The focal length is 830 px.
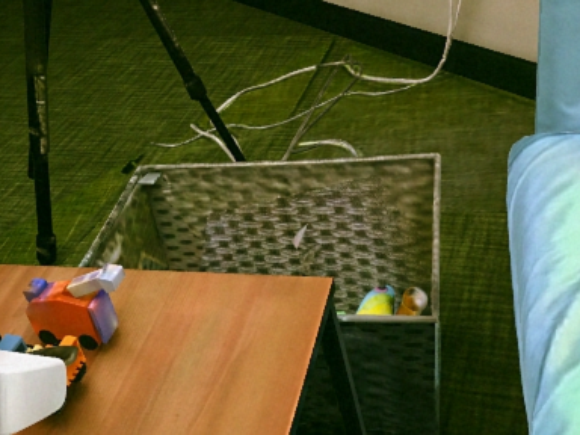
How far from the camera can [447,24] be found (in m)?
2.254

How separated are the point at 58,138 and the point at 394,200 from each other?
128.4 cm

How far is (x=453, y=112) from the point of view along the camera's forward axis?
2131 millimetres

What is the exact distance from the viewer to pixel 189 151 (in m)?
2.150

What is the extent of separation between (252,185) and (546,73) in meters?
0.495

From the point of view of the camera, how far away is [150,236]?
4.679ft

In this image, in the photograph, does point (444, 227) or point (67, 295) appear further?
point (444, 227)

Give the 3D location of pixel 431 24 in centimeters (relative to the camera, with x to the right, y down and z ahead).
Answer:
(39.0, -53.2, 230.4)

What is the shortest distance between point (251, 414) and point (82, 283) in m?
0.213

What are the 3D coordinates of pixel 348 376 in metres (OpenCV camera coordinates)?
(0.067, 0.184, 0.961)

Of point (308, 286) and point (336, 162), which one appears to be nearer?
point (308, 286)

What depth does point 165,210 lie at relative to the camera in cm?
143.7

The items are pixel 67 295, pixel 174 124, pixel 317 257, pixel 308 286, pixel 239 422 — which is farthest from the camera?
pixel 174 124

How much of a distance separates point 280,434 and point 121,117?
1.775m

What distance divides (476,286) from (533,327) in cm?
68.9

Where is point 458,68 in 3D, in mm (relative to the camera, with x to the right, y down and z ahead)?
(461, -408, 2289)

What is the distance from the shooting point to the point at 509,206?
1120 mm

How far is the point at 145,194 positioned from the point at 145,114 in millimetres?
1004

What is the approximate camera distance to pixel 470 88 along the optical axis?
2.228m

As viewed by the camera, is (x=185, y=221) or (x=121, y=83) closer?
(x=185, y=221)

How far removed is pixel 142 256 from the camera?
1391 millimetres

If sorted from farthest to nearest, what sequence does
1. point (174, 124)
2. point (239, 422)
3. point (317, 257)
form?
point (174, 124), point (317, 257), point (239, 422)

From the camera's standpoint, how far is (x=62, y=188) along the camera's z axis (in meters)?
2.084
